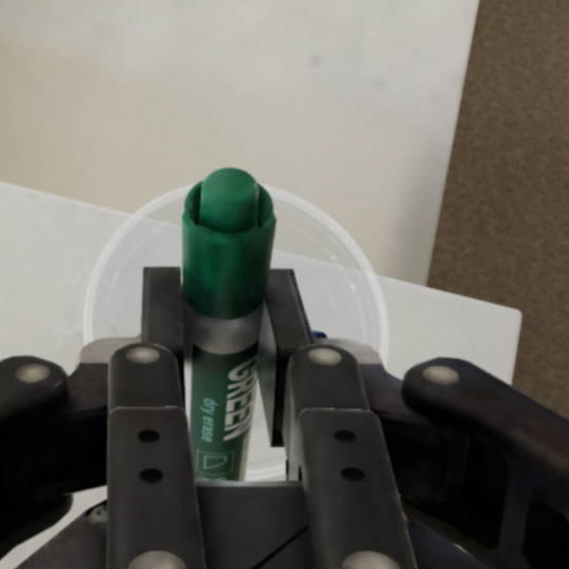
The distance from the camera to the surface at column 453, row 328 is 44.1 centimetres.
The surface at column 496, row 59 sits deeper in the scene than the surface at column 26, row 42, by 101.4 centimetres.
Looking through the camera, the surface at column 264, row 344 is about 20.4 centimetres away.
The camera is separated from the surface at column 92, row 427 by 16.7 centimetres.
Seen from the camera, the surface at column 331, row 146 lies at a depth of 68.5 centimetres.
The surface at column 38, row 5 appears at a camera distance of 68.6 centimetres.
